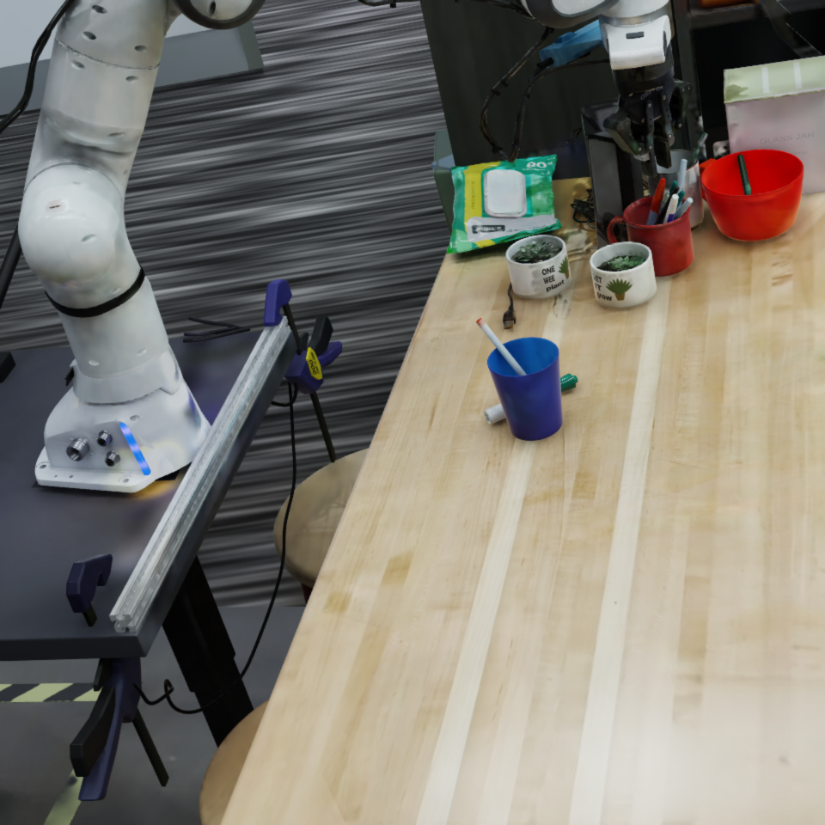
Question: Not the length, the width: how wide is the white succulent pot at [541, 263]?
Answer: about 0.3ft

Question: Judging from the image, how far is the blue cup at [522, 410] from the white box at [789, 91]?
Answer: about 2.1ft

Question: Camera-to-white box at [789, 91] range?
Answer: about 6.5ft

